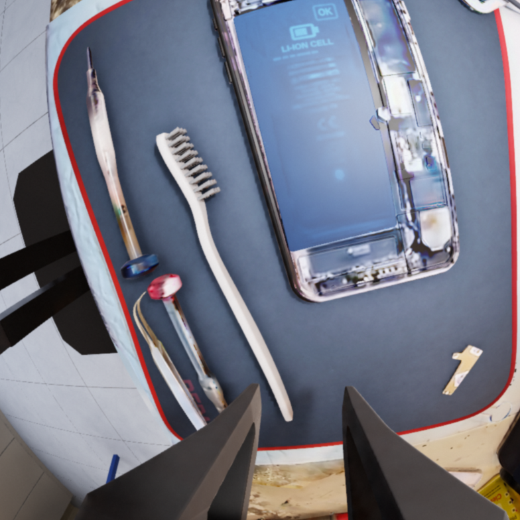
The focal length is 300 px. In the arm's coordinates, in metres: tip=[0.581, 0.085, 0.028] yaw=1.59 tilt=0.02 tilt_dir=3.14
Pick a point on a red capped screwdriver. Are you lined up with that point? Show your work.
Red capped screwdriver: pixel (171, 282)
Going straight down, the gripper lands at: (304, 339)
Offset right in the image ≈ -0.058 m
Offset up in the image ≈ 0.034 m
Image right, in the arm's axes = (cos(yaw), sin(yaw)) = (cos(1.59), sin(1.59)) = (-0.019, 1.000)
Image up, in the arm's axes = (-sin(yaw), cos(yaw)) = (-1.000, -0.019)
Move = offset right · image right + offset up · image up = -0.058 · (-0.019, 1.000) + 0.034 · (-1.000, -0.019) = (-0.033, -0.059) m
Goal = tip + move = (0.581, 0.085) + (-0.033, -0.059) = (0.548, 0.026) m
Distance to move = √((-0.033)² + (-0.059)²) = 0.068 m
Lined up (within 0.02 m)? 0.068 ≥ 0.02, so no
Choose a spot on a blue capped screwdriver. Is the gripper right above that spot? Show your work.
Blue capped screwdriver: pixel (131, 268)
Going straight down, the gripper lands at: (304, 339)
Offset right in the image ≈ -0.074 m
Offset up in the image ≈ 0.042 m
Image right, in the arm's axes = (cos(yaw), sin(yaw)) = (cos(1.59), sin(1.59)) = (-0.019, 1.000)
Image up, in the arm's axes = (-sin(yaw), cos(yaw)) = (-1.000, -0.019)
Move = offset right · image right + offset up · image up = -0.074 · (-0.019, 1.000) + 0.042 · (-1.000, -0.019) = (-0.041, -0.075) m
Goal = tip + move = (0.581, 0.085) + (-0.041, -0.075) = (0.540, 0.010) m
Distance to move = √((-0.041)² + (-0.075)²) = 0.085 m
Lined up (within 0.02 m)? 0.085 ≥ 0.02, so no
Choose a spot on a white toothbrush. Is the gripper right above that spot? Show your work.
White toothbrush: pixel (167, 152)
Going straight down, the gripper lands at: (304, 339)
Offset right in the image ≈ -0.055 m
Offset up in the image ≈ 0.090 m
Image right, in the arm's axes = (cos(yaw), sin(yaw)) = (cos(1.59), sin(1.59)) = (-0.019, 1.000)
Image up, in the arm's axes = (-sin(yaw), cos(yaw)) = (-1.000, -0.019)
Move = offset right · image right + offset up · image up = -0.055 · (-0.019, 1.000) + 0.090 · (-1.000, -0.019) = (-0.089, -0.057) m
Goal = tip + move = (0.581, 0.085) + (-0.089, -0.057) = (0.492, 0.028) m
Distance to move = √((-0.089)² + (-0.057)²) = 0.106 m
Lined up (within 0.02 m)? 0.106 ≥ 0.02, so no
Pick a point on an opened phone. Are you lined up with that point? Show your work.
Opened phone: pixel (295, 45)
Going straight down, the gripper lands at: (304, 339)
Offset right in the image ≈ -0.004 m
Offset up in the image ≈ 0.132 m
Image right, in the arm's axes = (cos(yaw), sin(yaw)) = (cos(1.59), sin(1.59)) = (-0.019, 1.000)
Image up, in the arm's axes = (-sin(yaw), cos(yaw)) = (-1.000, -0.019)
Move = offset right · image right + offset up · image up = -0.004 · (-0.019, 1.000) + 0.132 · (-1.000, -0.019) = (-0.132, -0.007) m
Goal = tip + move = (0.581, 0.085) + (-0.132, -0.007) = (0.449, 0.078) m
Distance to move = √((-0.132)² + (-0.007)²) = 0.132 m
Lined up (within 0.02 m)? 0.132 ≥ 0.02, so no
